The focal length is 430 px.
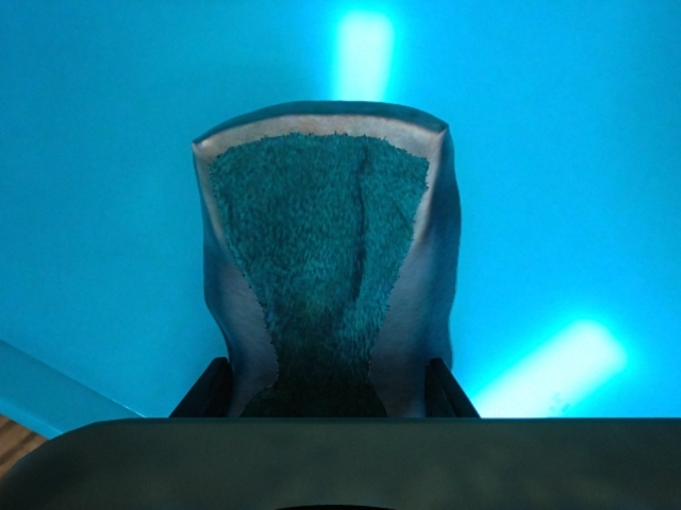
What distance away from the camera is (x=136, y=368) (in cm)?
17.2

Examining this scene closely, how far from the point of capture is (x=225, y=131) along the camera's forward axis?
0.097 m

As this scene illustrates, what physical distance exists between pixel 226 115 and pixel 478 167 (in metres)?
0.097

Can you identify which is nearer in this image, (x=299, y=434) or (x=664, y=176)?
(x=299, y=434)

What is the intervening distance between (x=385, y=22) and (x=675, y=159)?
0.396 ft

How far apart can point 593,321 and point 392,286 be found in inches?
4.53

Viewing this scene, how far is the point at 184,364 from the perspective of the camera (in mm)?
172

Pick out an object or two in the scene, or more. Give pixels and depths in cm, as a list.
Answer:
- sponge (304, 256): 9.5 cm

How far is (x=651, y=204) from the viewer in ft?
0.538

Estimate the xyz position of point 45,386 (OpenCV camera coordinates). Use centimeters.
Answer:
(-11.5, 5.1, 16.6)

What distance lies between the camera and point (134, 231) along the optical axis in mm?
165

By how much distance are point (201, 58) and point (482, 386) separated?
0.546 feet

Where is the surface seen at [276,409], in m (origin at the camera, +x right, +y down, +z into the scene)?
(-0.016, 0.038, 0.106)

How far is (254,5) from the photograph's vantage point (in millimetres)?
155

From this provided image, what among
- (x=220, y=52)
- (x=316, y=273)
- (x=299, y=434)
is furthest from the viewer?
(x=220, y=52)

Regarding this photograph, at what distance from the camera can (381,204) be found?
0.092 m

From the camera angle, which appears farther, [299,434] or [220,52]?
[220,52]

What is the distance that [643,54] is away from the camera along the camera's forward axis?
0.157 m
